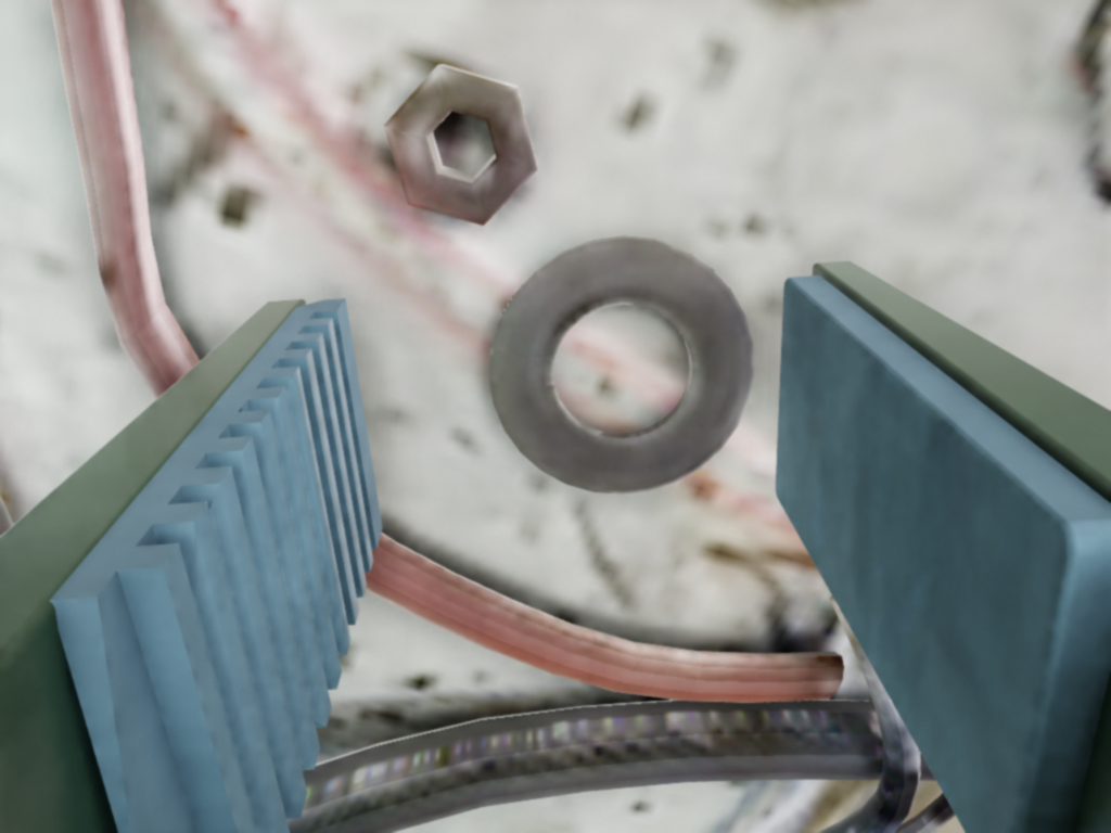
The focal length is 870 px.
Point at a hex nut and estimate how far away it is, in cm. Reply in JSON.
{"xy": [430, 194], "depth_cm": 8.4}
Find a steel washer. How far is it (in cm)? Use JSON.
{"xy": [714, 404], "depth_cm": 9.8}
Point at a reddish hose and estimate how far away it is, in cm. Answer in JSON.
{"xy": [411, 588], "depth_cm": 10.1}
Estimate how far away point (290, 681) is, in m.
0.056
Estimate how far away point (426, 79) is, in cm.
8.0
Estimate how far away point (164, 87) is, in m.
0.086
